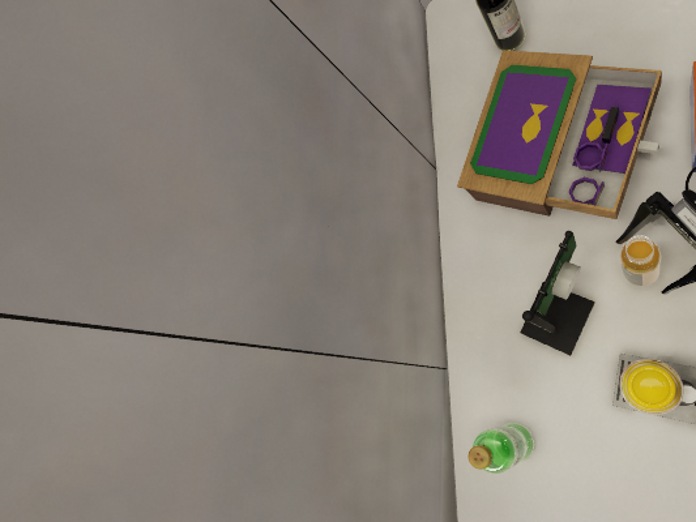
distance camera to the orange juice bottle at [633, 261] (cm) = 75
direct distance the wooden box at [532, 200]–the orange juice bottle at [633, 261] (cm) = 21
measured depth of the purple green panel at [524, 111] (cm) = 94
